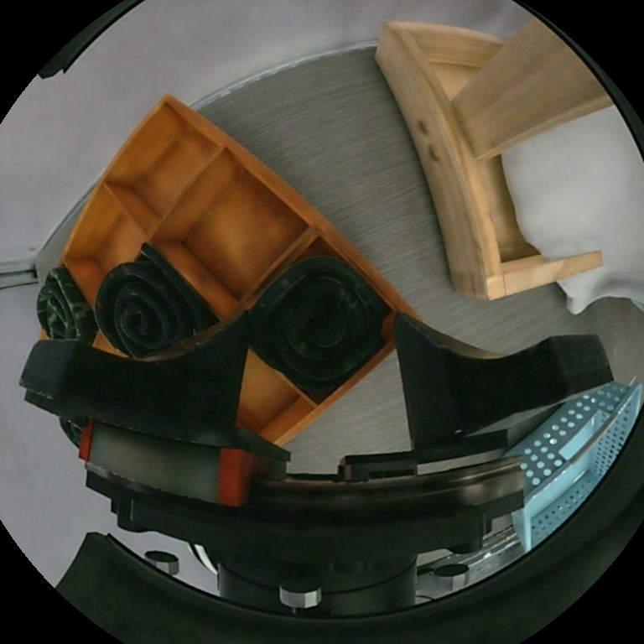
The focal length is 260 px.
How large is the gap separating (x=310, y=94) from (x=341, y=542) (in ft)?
0.872

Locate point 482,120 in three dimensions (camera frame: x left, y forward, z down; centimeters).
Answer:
(-9.5, 10.0, -11.9)

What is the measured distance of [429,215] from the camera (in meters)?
0.187

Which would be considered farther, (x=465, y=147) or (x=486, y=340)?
(x=486, y=340)

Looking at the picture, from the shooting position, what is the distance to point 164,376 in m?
0.068

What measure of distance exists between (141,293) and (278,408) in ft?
0.478

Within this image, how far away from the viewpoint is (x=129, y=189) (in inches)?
6.78

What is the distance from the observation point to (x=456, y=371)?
79mm

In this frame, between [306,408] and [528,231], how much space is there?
226mm

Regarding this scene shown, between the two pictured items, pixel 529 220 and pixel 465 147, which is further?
pixel 529 220

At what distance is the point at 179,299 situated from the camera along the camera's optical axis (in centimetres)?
15.0

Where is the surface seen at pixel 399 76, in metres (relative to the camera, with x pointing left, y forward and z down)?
(-0.062, 0.136, -0.197)

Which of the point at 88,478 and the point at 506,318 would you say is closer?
the point at 88,478

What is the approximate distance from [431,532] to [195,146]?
26.3cm

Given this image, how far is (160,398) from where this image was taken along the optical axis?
0.212 ft

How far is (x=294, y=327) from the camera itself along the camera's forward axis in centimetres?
14.5

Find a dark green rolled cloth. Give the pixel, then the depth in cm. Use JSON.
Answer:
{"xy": [316, 371], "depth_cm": 15.8}

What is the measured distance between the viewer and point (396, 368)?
0.214 metres
